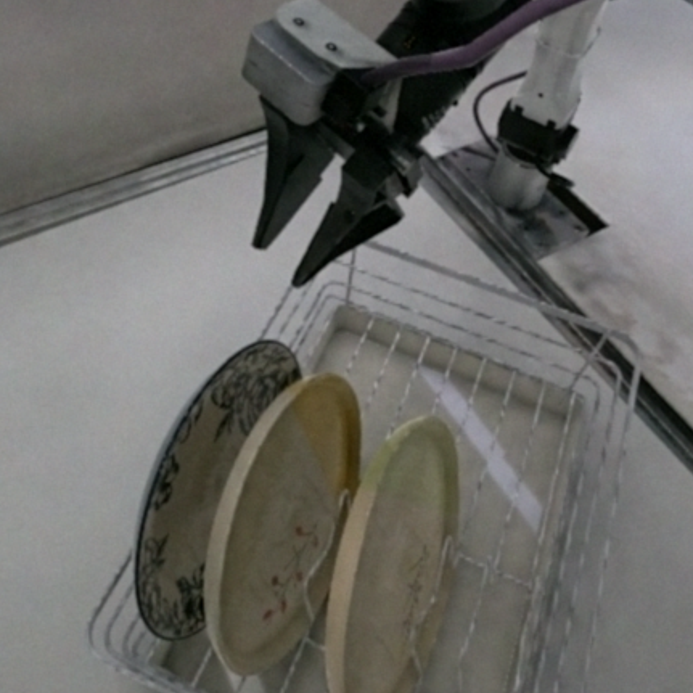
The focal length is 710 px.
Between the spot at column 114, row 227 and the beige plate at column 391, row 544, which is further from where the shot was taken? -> spot at column 114, row 227
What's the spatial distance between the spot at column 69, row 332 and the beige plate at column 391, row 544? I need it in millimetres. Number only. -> 444
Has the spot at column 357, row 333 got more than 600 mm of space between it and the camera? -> yes
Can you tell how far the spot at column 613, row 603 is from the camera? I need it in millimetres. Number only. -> 667
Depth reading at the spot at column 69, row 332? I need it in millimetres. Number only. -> 762
